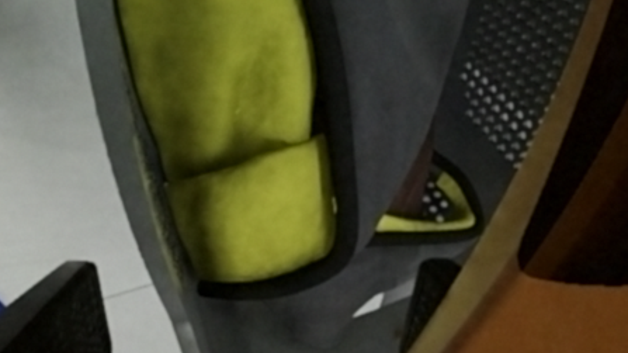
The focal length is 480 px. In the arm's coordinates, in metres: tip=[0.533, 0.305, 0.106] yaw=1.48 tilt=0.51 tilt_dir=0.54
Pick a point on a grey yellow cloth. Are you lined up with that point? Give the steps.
Grey yellow cloth: pixel (201, 24)
Where the gripper would land: (151, 30)
Error right in the image ≈ 0.016 m
Error up in the image ≈ 0.001 m
Image right, in the arm's axes = (cos(yaw), sin(yaw)) = (cos(1.48), sin(1.48)) = (0.091, 0.996)
Image up, in the arm's axes = (-sin(yaw), cos(yaw)) = (-0.996, 0.091)
Move = error right × image right + error up × image up = 0.016 × (0.091, 0.996) + 0.001 × (-0.996, 0.091) = (0.000, 0.016) m
Goal = tip + move = (0.533, 0.305) + (0.000, 0.016) = (0.533, 0.321) m
Distance to move = √(0.000² + 0.016²) = 0.016 m
Lined up (within 0.02 m)? 0.016 < 0.02, so yes
